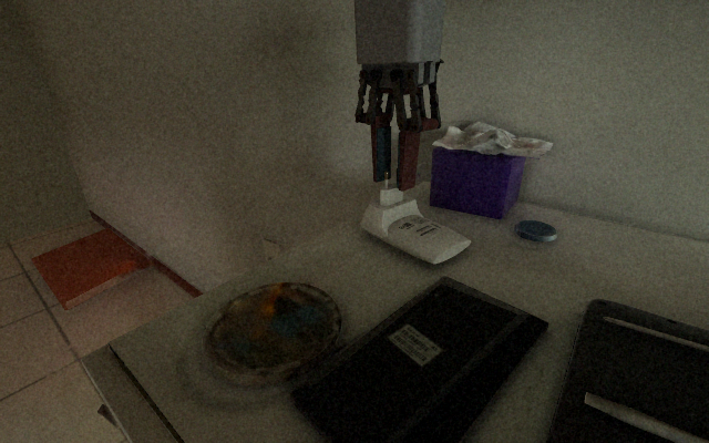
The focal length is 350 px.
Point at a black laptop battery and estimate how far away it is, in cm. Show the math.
Location: (356, 393)
Endpoints: (386, 319), (471, 429)
Apparent size = sqrt((471 - 386)^2 + (429 - 319)^2) = 139 px
Real size ≈ 8.4 cm
Depth = focal length * real size / apparent size = 350 * 8.4 / 139 = 21.2 cm
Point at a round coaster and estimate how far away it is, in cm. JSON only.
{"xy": [300, 313], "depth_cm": 26.9}
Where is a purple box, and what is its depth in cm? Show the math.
Location: (470, 173)
Endpoints: (430, 173), (519, 189)
Apparent size = sqrt((519 - 430)^2 + (189 - 173)^2) = 90 px
Real size ≈ 12.1 cm
Depth = focal length * real size / apparent size = 350 * 12.1 / 90 = 47.1 cm
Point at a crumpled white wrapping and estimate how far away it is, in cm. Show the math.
Location: (507, 145)
Endpoints: (446, 132), (550, 149)
Apparent size = sqrt((550 - 446)^2 + (149 - 132)^2) = 105 px
Real size ≈ 12.5 cm
Depth = focal length * real size / apparent size = 350 * 12.5 / 105 = 41.7 cm
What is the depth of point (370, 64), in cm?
34.6
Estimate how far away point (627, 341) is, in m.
0.21
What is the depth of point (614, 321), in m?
0.22
